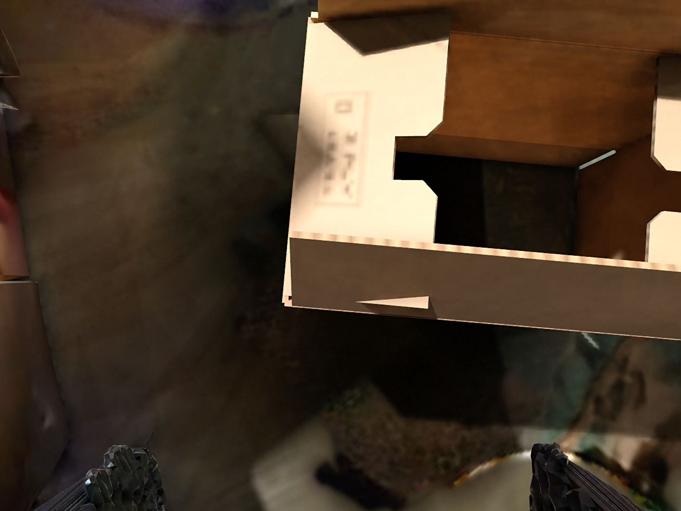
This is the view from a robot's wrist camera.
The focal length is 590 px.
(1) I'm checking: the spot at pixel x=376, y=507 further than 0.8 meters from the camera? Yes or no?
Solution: No.
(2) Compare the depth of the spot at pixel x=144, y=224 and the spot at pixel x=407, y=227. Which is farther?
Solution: The spot at pixel x=144, y=224.
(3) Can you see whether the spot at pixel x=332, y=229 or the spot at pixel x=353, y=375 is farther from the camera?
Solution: The spot at pixel x=353, y=375.
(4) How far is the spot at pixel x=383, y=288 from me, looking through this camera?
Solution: 0.264 meters.
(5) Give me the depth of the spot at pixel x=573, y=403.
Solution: 0.551 meters.
